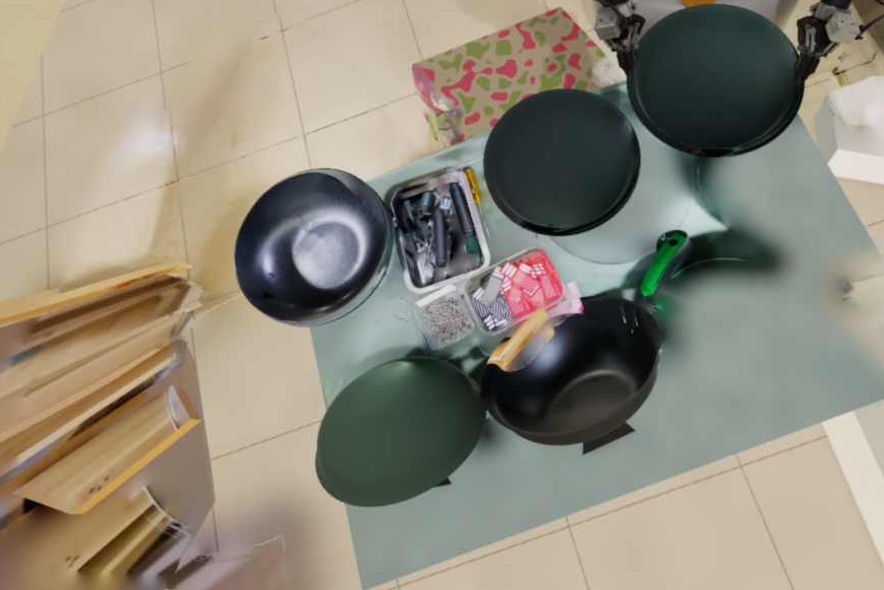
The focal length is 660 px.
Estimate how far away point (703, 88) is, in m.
1.354
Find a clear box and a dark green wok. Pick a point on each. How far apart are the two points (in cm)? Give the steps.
Clear box: pixel (433, 297), depth ≈ 138.9 cm
Dark green wok: pixel (728, 70), depth ≈ 135.9 cm
Difference in the image plane ≈ 76.9 cm
Depth difference = 138.9 - 135.9 = 3.0 cm
Distance = √(difference in the image plane² + depth difference²) = √(76.9² + 3.0²) = 77.0 cm
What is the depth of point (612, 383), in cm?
123.1
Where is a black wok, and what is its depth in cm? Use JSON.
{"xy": [595, 385], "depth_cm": 124.2}
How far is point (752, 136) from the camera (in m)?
1.283
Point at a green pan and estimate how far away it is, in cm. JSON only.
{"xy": [416, 400], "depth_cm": 114.4}
